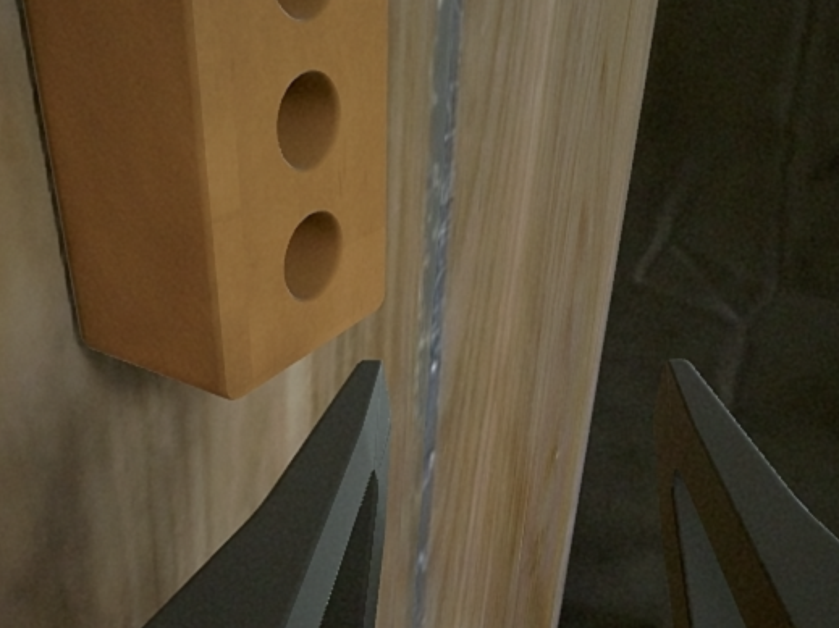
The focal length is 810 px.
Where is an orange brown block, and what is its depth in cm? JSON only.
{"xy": [209, 142], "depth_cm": 13.3}
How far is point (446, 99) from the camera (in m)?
0.285
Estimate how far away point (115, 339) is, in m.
0.162
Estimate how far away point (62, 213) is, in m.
0.155
